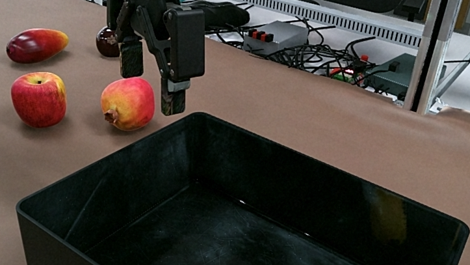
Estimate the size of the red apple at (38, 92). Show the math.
True size ≈ 8.1 cm
Endpoints: (38, 72), (38, 128)
Size in pixels = 128 - 72 = 56 px
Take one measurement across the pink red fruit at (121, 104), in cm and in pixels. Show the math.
True size ≈ 7.5 cm
Endpoints: (102, 108), (154, 100)
Size in pixels = √((154 - 102)² + (108 - 100)²) = 53 px
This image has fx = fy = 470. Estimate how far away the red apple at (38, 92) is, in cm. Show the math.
Depth = focal length · true size / size in pixels = 470 · 8.1 / 56 = 68.0 cm
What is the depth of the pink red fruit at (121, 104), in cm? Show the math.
Depth = focal length · true size / size in pixels = 470 · 7.5 / 53 = 66.5 cm
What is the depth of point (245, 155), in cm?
54.4
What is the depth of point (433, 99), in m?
1.050
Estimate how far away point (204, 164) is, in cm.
58.5
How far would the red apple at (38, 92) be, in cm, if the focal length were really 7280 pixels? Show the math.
Depth = focal length · true size / size in pixels = 7280 · 8.1 / 56 = 1053.0 cm
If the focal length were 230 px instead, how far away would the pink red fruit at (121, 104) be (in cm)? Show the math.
Depth = focal length · true size / size in pixels = 230 · 7.5 / 53 = 32.5 cm
